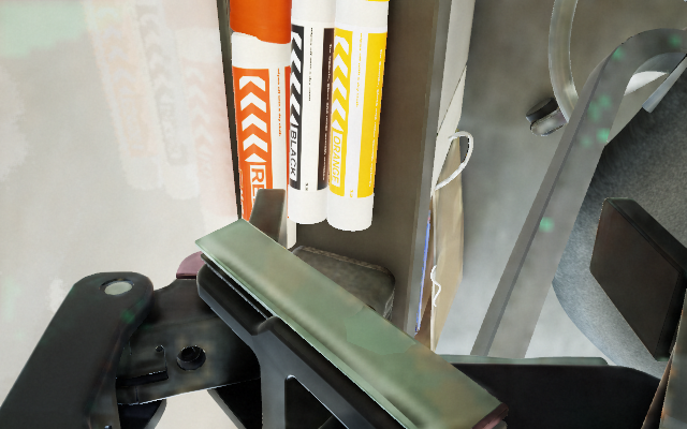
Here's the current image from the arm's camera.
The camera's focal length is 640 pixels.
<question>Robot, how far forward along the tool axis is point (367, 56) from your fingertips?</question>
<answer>6.5 cm</answer>
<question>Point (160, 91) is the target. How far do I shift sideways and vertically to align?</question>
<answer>Left: 8.1 cm; up: 2.1 cm</answer>
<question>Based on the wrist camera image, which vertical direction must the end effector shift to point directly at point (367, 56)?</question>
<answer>Up</answer>
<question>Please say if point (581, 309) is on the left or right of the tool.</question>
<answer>Right</answer>
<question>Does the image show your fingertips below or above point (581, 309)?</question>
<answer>Above</answer>
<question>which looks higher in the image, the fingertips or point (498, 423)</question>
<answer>The fingertips</answer>
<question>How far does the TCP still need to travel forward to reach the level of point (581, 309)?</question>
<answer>21.9 cm</answer>
